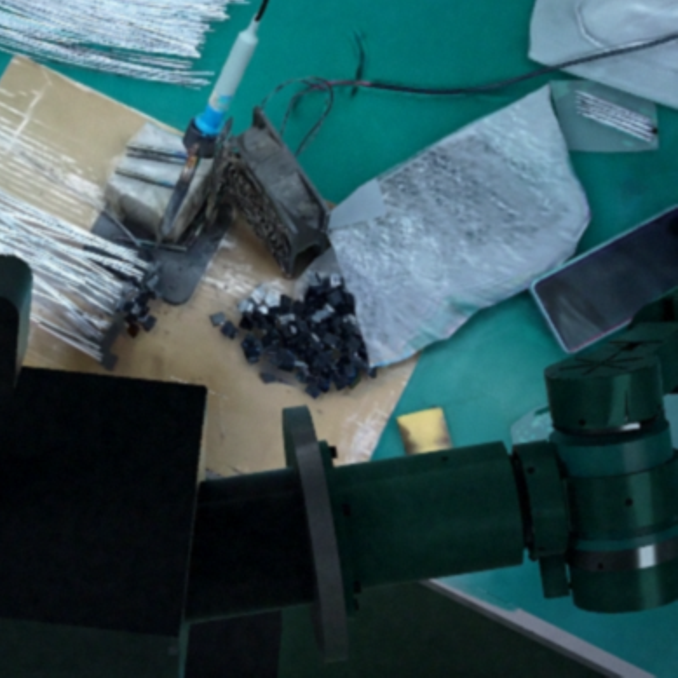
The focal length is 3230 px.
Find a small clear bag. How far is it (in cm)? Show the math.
Pixel: (598, 128)
Edges: (558, 115), (656, 115)
Size in pixels = 656 − 558 = 98 px
Real size ≈ 9.1 cm
Distance from the camera = focal length × real size / size in pixels = 3230 × 9.1 / 98 = 299.9 cm
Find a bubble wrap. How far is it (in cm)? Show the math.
Pixel: (427, 216)
Edges: (402, 161), (491, 304)
Size in pixels = √((491 − 402)² + (304 − 161)²) = 168 px
Real size ≈ 15.5 cm
Distance from the camera = focal length × real size / size in pixels = 3230 × 15.5 / 168 = 298.0 cm
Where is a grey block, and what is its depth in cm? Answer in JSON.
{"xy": [135, 201], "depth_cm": 291.4}
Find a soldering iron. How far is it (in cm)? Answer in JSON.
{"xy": [206, 142], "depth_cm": 278.0}
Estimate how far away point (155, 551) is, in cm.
199.5
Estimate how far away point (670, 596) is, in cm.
208.0
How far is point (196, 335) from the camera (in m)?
2.935
